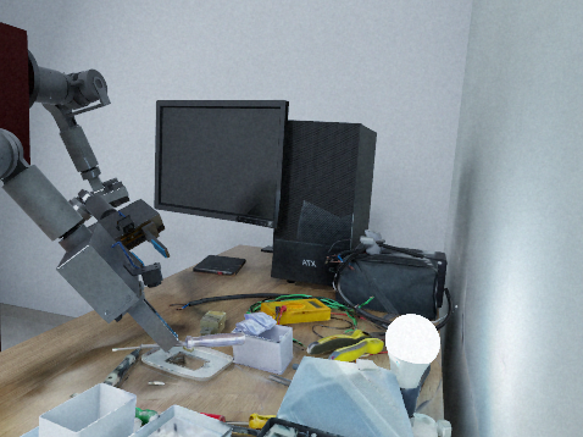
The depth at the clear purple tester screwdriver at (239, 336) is 2 ft.
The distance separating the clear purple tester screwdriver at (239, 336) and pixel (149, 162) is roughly 6 ft.
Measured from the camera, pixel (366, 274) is 3 ft away.
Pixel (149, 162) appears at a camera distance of 8 ft.
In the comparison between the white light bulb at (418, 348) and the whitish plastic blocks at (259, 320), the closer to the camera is the white light bulb.
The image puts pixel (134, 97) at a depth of 8 ft.
